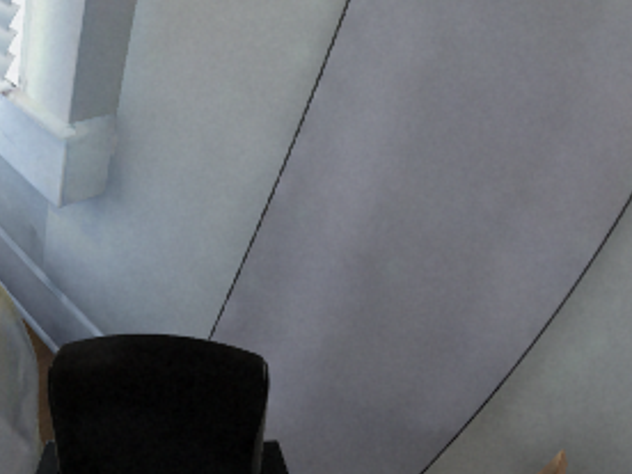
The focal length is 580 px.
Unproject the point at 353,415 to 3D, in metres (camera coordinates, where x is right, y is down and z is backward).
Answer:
(0.054, 0.220, -0.700)

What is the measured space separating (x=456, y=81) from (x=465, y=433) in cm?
44.6

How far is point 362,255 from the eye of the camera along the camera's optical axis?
644 millimetres

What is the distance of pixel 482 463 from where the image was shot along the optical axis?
725 millimetres

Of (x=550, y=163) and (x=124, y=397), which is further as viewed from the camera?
(x=550, y=163)

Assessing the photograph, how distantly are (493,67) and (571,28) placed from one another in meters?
0.086

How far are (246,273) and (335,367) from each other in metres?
0.165

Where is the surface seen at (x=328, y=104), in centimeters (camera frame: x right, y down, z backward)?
(1.6, -14.2, -61.8)

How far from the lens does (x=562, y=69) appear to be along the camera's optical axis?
49.1 cm

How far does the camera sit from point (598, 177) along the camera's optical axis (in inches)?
19.64

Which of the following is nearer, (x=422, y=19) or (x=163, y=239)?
(x=422, y=19)

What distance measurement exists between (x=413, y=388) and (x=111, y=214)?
24.74 inches

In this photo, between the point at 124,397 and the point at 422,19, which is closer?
the point at 124,397

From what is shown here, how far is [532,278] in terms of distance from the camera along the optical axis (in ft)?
1.816

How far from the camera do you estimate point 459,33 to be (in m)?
0.529

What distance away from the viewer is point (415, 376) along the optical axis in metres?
0.645

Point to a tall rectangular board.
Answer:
[479,115]

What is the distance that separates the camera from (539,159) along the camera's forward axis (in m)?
0.523
